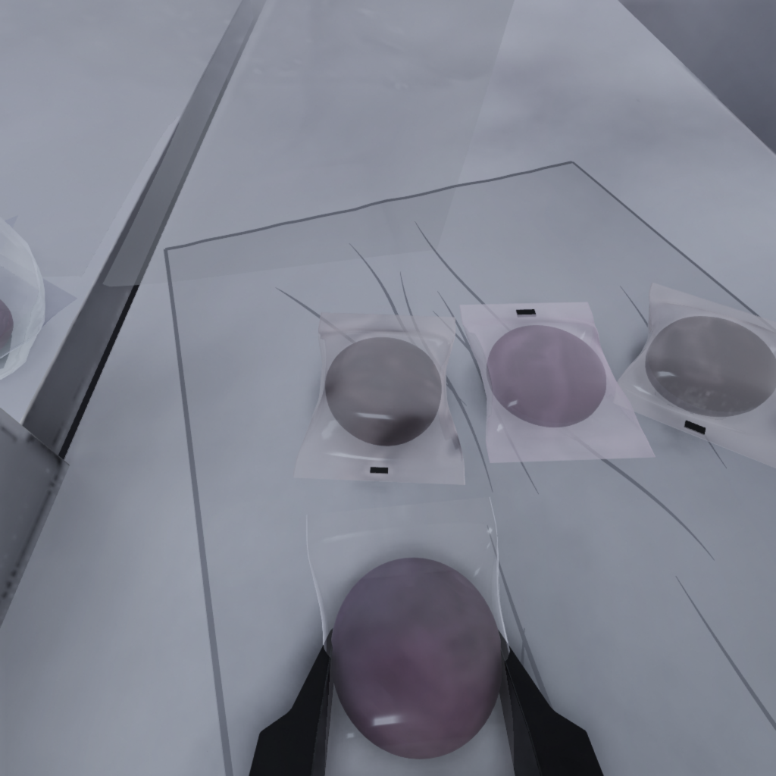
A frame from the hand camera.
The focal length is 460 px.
> Sideways distance, fingertips to the grey packaged disc at column 389, row 376?
left by 0.7 cm
> How far does the mauve packaged disc at column 558, row 345 sit to either side of the jaws?
(a) left by 5.9 cm
(b) right by 5.9 cm
(b)
> Along the tool's pointing axis, how far past the tip is the grey packaged disc at column 389, row 376?
(a) 6.3 cm
(b) 12.9 cm
(c) 54.2 cm
(d) 26.4 cm
(a)
